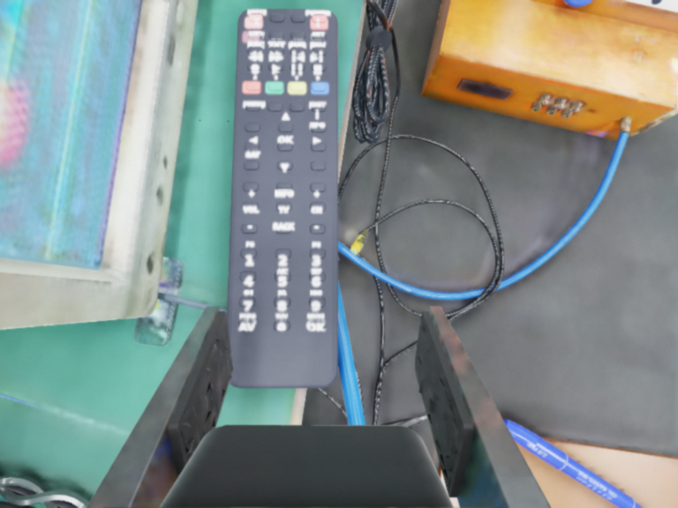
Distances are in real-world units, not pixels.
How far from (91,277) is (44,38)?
0.223 ft

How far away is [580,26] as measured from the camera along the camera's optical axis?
0.352 metres

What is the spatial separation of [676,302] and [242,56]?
17.14 inches

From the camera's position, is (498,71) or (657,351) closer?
(498,71)

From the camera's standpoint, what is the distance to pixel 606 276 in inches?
15.32

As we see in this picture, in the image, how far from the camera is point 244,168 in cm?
18.0

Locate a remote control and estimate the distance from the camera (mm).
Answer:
(267, 341), 170 mm

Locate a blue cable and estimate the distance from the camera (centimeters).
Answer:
(606, 183), 36.8 centimeters

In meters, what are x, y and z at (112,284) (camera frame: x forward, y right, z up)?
(0.136, -0.077, -0.010)

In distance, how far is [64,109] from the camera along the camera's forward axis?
0.115 metres

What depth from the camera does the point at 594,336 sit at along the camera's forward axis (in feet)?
1.249

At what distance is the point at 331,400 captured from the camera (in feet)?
1.180

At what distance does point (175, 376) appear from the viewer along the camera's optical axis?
0.315 feet

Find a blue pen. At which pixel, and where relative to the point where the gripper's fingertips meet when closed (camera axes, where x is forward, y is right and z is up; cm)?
(603, 487), offset (21.3, 22.3, -16.6)

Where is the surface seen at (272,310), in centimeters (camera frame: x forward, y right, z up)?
(17.2, -2.9, -2.4)

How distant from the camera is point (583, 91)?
348mm

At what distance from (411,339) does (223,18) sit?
289 millimetres

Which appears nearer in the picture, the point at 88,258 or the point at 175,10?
the point at 88,258

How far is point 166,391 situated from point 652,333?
44.2cm
